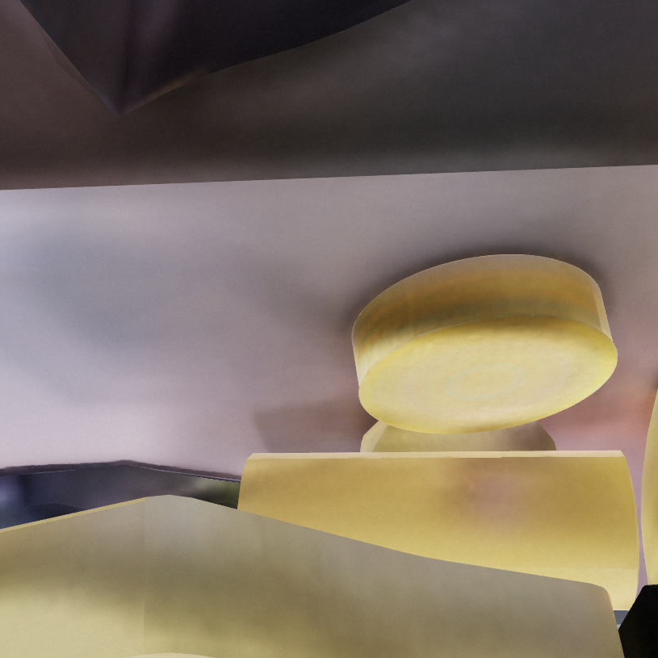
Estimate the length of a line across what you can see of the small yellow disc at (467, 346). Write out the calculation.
True size ≈ 5.3 cm
Edges: (356, 365), (608, 323)
Apparent size = √((608 - 356)² + (365 - 323)²) = 255 px
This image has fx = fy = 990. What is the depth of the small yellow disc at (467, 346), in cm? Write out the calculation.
Distance = focal length × true size / apparent size = 990 × 5.3 / 255 = 20.6 cm
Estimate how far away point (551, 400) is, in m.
0.229
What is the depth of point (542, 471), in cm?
23.6
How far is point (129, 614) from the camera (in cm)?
8.4
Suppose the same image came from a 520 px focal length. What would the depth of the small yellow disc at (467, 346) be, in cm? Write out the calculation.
Distance = focal length × true size / apparent size = 520 × 5.3 / 255 = 10.8 cm
